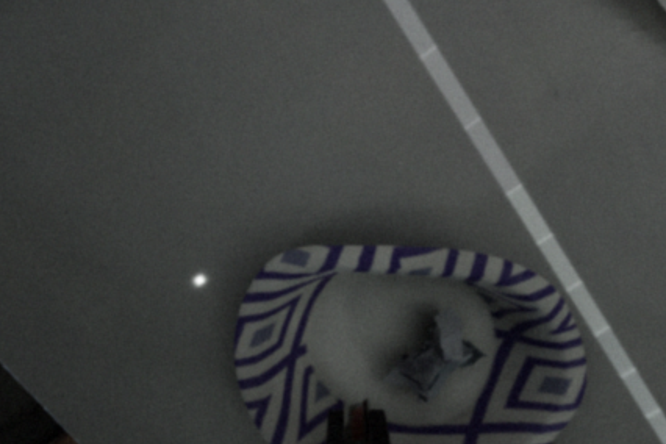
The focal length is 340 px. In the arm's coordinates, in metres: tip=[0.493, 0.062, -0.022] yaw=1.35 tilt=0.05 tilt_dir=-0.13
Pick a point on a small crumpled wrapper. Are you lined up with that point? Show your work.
Small crumpled wrapper: at (435, 363)
Going straight down, the gripper lands at: (354, 379)
Offset right in the image ≈ 0.040 m
Offset up in the image ≈ 0.021 m
Image right, in the arm's axes = (cos(yaw), sin(yaw)) = (cos(1.35), sin(1.35)) = (0.219, 0.976)
Image up, in the arm's axes = (-sin(yaw), cos(yaw)) = (-0.976, 0.219)
Move = offset right * image right + offset up * image up = 0.040 * (0.219, 0.976) + 0.021 * (-0.976, 0.219) = (-0.012, 0.044) m
Target = tip + move = (0.493, 0.062) + (-0.012, 0.044) = (0.481, 0.106) m
Distance to move = sqrt((-0.012)^2 + 0.044^2) = 0.046 m
Lined up (within 0.02 m)? 0.046 >= 0.02, so no
